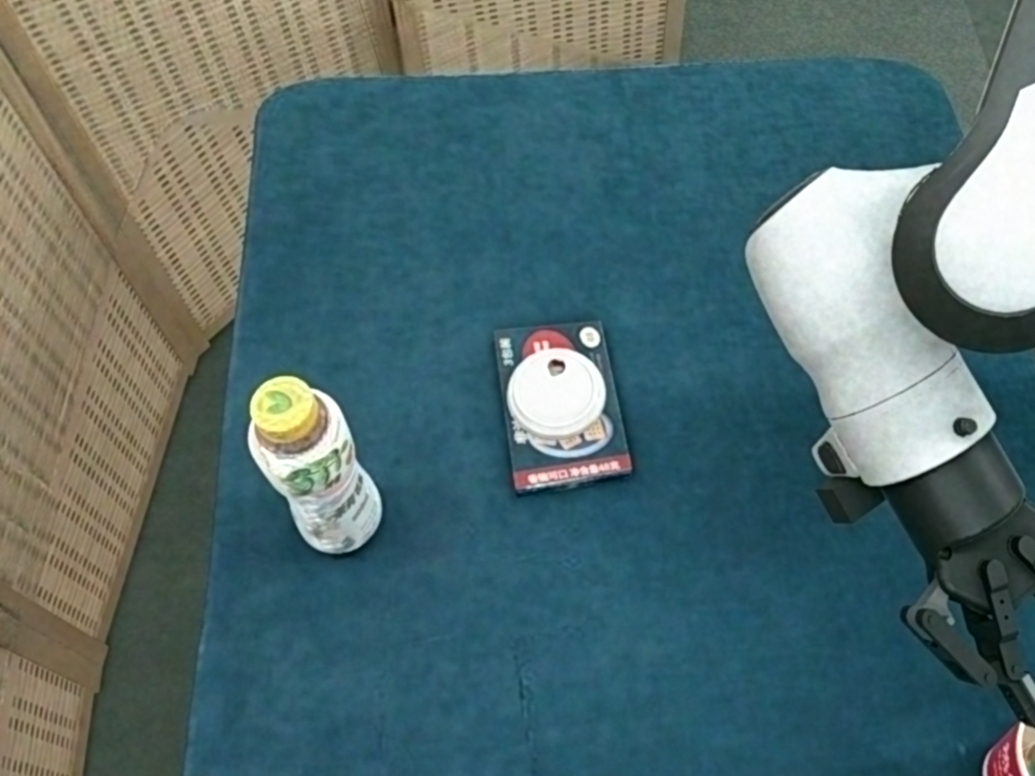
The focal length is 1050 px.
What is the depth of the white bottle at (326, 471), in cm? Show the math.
True size ≈ 5.3 cm
Opposite edges: (283, 494), (355, 457)
Size in pixels = √((355 - 283)² + (494 - 457)²) = 81 px
Depth = focal length · true size / size in pixels = 1050 · 5.3 / 81 = 68.7 cm
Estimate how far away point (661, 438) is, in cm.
89.0
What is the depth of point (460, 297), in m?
0.96
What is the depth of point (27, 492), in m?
1.25
